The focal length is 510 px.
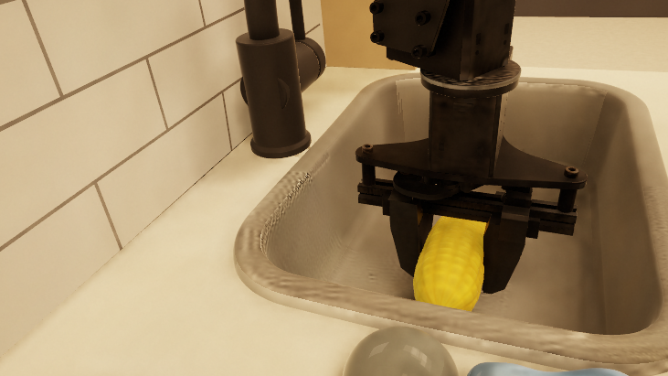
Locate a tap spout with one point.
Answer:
(264, 12)

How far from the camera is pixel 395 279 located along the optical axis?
0.290m

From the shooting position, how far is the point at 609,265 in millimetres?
256

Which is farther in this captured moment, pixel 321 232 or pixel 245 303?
pixel 321 232

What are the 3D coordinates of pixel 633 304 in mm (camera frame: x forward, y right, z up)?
(201, 118, -46)

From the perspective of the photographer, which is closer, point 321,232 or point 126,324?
point 126,324

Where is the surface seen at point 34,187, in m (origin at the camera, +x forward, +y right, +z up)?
(0.186, -0.109, 0.000)

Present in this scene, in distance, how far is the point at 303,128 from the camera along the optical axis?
296 millimetres

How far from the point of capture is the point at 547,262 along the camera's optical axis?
29.1 centimetres

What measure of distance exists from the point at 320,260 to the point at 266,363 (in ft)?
0.387

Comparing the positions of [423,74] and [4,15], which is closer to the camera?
[4,15]

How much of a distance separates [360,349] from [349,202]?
169mm

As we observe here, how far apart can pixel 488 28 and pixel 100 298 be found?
0.600 ft

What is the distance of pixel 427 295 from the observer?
0.734ft

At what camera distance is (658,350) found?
15.4 cm

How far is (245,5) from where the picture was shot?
26.0cm

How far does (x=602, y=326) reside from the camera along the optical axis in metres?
0.240

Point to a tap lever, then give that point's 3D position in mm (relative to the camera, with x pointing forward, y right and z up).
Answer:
[298, 24], at (304, -21, 97)

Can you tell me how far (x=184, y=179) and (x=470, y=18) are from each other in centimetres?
16.2
